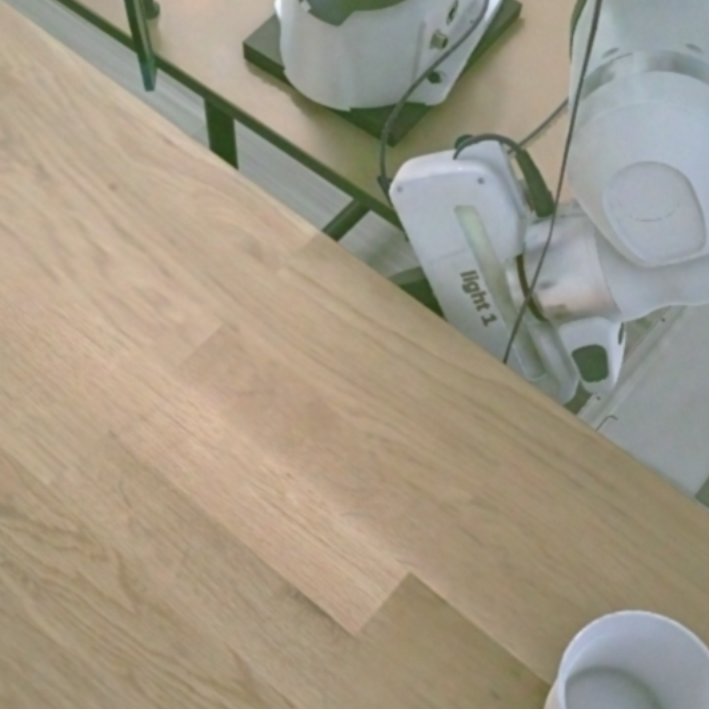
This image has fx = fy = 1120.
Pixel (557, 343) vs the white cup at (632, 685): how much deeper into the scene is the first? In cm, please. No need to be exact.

14 centimeters

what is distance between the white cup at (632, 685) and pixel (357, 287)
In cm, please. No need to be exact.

30 centimeters

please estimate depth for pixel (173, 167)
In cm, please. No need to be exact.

79 centimeters

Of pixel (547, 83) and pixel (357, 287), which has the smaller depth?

pixel (357, 287)

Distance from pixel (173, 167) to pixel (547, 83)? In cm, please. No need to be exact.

40 centimeters

